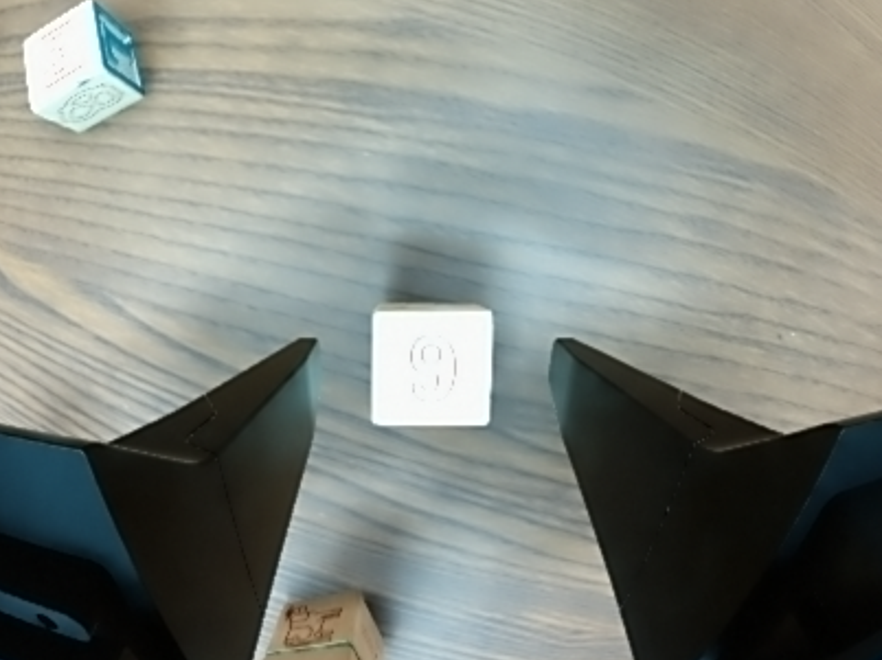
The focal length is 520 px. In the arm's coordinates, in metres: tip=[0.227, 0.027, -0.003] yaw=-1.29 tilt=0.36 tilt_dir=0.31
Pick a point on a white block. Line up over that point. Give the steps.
White block: at (435, 376)
Going straight down, the gripper lands at: (432, 350)
Error right in the image ≈ 0.000 m
Error up in the image ≈ -0.006 m
Image right, in the arm's axes = (cos(yaw), sin(yaw)) = (cos(-1.29), sin(-1.29)) = (0.277, -0.961)
Image up, in the arm's axes = (-sin(yaw), cos(yaw)) = (0.961, 0.277)
Move = error right × image right + error up × image up = 0.000 × (0.277, -0.961) + (-0.006) × (0.961, 0.277) = (-0.006, -0.002) m
Target = tip + move = (0.227, 0.027) + (-0.006, -0.002) = (0.221, 0.025) m
Length of the move = √((-0.006)² + (-0.002)²) = 0.006 m
Already lined up (within 0.02 m)? 0.006 < 0.02, so yes
